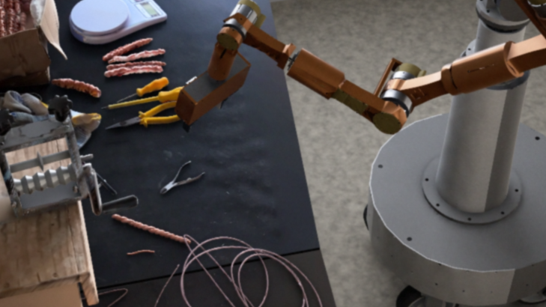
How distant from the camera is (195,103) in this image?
2055 millimetres

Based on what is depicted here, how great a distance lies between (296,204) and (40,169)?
0.555 metres

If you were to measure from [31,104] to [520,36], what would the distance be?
42.10 inches

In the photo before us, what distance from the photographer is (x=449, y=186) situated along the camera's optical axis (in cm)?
263.7

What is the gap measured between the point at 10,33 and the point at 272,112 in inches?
23.47

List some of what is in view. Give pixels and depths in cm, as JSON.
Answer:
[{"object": "white kitchen scale", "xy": [142, 10], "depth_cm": 255.2}, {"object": "short orange screwdriver", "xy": [162, 83], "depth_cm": 239.1}]

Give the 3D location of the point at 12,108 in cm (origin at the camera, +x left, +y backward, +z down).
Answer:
(56.1, -228.9, -9.6)

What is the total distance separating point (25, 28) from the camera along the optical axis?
2371 millimetres

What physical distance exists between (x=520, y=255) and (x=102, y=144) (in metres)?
1.042

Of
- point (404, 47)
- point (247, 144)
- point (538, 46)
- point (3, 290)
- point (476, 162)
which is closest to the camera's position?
point (3, 290)

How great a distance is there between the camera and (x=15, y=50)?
2295 millimetres

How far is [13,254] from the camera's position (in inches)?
68.37

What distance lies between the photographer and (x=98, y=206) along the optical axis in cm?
184.2

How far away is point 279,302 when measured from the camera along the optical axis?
200.5cm

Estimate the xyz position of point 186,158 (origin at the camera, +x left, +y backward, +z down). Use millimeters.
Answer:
(183, -2258, 10)

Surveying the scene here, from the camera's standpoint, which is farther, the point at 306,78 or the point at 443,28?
the point at 443,28

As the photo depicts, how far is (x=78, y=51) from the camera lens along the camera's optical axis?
98.15 inches

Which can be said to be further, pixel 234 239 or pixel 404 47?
pixel 404 47
